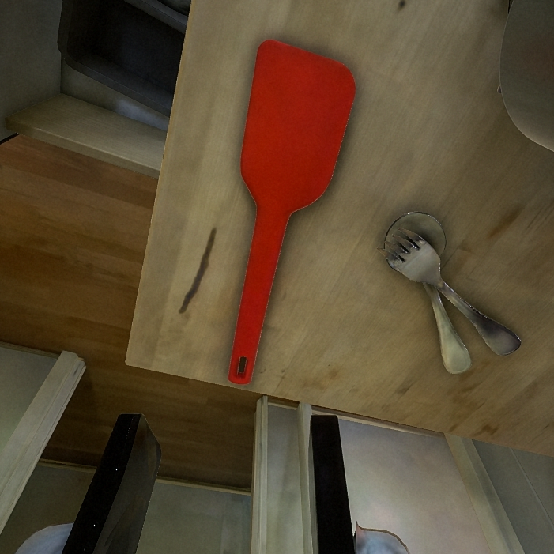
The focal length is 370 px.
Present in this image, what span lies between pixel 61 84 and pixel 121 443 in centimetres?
40.6

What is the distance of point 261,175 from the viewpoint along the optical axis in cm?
22.6

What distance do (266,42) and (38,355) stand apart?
1.808 metres

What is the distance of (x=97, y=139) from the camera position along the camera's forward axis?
1.078ft

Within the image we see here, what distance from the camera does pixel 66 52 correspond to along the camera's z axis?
0.323m

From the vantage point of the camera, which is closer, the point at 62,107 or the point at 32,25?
the point at 32,25

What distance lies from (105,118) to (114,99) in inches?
1.18

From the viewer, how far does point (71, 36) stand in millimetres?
320

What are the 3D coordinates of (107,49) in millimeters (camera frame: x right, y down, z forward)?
(-158, -213, 359)

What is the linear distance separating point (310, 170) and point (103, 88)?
27.6cm

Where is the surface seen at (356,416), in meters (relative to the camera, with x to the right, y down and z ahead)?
(0.414, 0.725, 1.913)

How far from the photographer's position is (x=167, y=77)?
0.373m

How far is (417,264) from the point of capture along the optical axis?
26.4cm

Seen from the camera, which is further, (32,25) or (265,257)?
(32,25)

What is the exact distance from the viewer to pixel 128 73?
361 millimetres

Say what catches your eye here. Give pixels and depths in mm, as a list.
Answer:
- silver spoon (449, 348): 321 mm
- red spatula (306, 103): 203 mm
- silver fork (425, 268): 265 mm

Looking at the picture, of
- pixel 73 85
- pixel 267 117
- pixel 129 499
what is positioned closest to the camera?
pixel 129 499

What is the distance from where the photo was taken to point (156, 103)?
346mm
